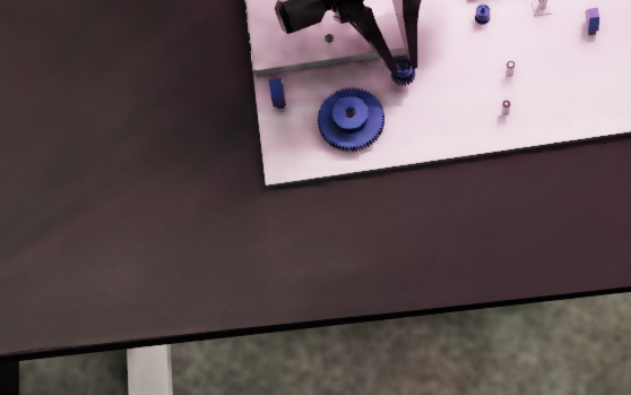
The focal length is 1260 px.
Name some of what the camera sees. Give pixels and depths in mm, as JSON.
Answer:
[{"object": "large blue gear", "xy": [337, 113], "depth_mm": 1162}]

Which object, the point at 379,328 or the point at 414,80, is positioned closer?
the point at 414,80

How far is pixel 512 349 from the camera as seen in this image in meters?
1.905

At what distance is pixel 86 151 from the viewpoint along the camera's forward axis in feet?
3.946

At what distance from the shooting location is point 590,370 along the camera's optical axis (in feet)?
6.174

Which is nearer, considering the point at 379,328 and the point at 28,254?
the point at 28,254

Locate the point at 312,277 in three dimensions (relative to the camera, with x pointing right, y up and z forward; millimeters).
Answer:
(-3, -73, 1136)

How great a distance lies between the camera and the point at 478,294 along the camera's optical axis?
1.115 meters

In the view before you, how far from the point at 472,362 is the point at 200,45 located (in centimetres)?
85.6

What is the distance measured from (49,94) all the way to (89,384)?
82.5 centimetres

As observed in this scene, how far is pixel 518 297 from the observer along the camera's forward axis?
3.645ft

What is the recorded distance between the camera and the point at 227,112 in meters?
1.203

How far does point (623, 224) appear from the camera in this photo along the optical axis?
112.5 centimetres

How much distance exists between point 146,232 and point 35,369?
88.0 cm

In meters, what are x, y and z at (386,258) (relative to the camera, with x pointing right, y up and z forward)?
(0.064, -0.055, 1.136)

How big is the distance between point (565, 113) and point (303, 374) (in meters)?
0.872

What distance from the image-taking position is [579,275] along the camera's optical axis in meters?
1.113
